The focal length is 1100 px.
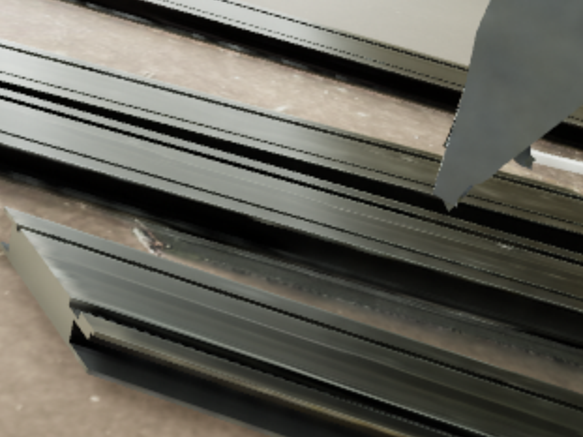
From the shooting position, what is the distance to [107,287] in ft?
0.887

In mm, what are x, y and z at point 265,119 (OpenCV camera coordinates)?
(-10, -37, 409)

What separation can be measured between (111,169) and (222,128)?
0.214 feet

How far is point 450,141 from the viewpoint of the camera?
21.8 cm

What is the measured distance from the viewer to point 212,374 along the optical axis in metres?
0.249

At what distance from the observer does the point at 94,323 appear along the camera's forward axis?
0.255 m

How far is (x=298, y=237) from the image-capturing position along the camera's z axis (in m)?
0.335

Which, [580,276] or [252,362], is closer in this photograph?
[252,362]

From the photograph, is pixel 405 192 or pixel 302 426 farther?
pixel 405 192

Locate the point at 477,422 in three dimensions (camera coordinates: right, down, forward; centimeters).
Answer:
(4.3, 4.7, 25.6)

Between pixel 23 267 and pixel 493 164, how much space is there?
132mm

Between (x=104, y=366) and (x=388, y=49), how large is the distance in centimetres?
31.8

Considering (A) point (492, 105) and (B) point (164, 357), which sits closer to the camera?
(A) point (492, 105)

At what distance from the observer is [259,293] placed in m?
0.286

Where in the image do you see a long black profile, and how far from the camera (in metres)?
(29, 128), 0.347 metres

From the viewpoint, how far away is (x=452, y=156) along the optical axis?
0.721 ft

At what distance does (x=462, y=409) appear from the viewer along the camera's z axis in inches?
10.20

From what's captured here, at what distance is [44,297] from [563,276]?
0.530 feet
